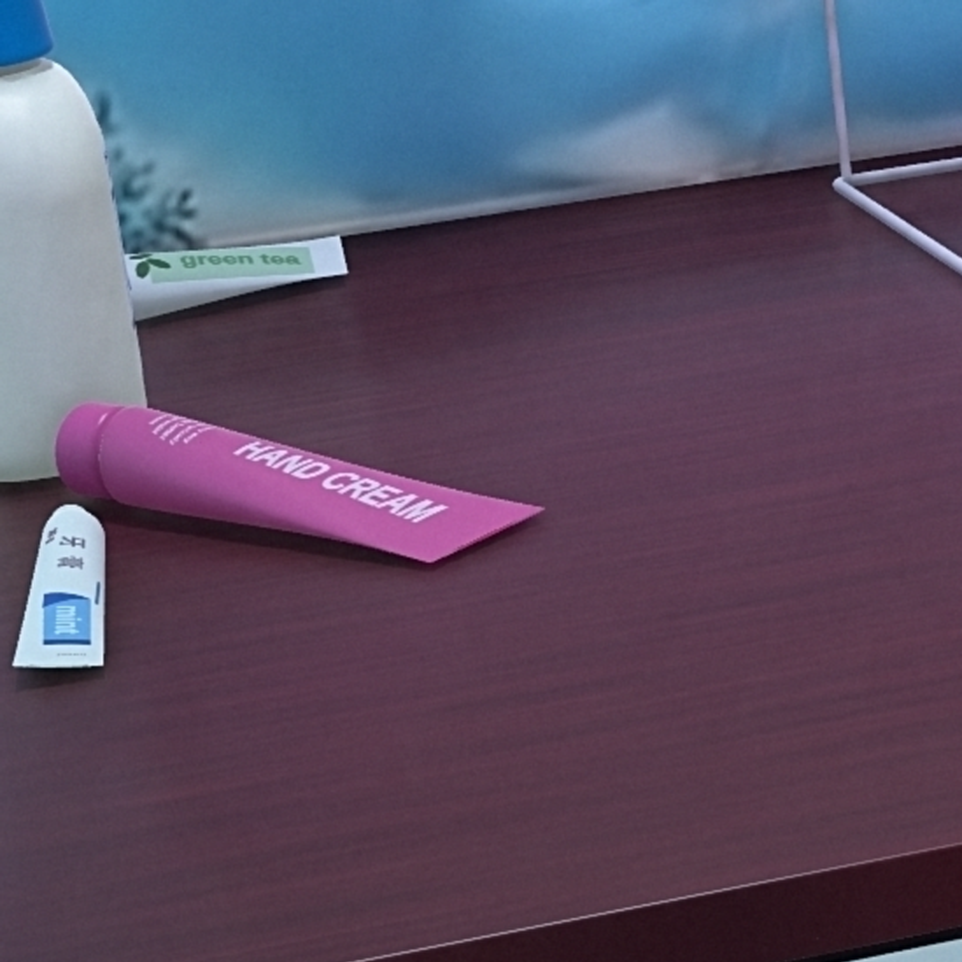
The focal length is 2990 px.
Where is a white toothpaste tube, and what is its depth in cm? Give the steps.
Location: (55, 624)
Opposite edges: (31, 587), (105, 589)
Size in pixels = √((105 − 31)² + (589 − 587)²) = 74 px
Physical size ≈ 1.9 cm
Distance = focal length × physical size ÷ size in pixels = 2990 × 1.9 ÷ 74 = 76.8 cm
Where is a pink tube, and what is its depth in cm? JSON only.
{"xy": [144, 463], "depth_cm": 87.6}
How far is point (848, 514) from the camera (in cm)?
83.8
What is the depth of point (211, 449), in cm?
87.2
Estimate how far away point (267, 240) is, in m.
1.195
